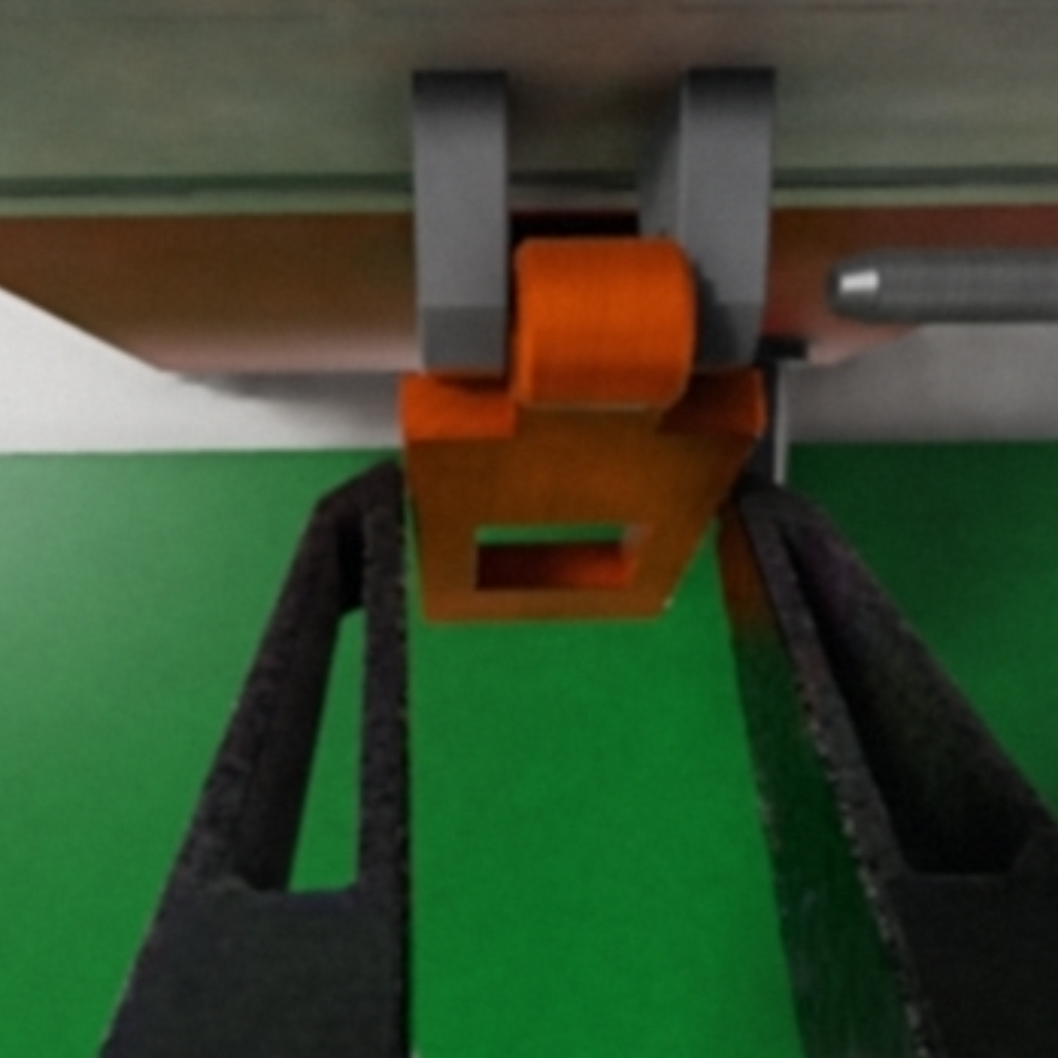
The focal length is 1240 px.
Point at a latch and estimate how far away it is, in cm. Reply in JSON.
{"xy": [622, 310], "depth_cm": 8.5}
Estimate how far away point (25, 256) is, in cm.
14.9
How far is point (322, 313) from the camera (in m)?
0.19
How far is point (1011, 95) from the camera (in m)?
0.10
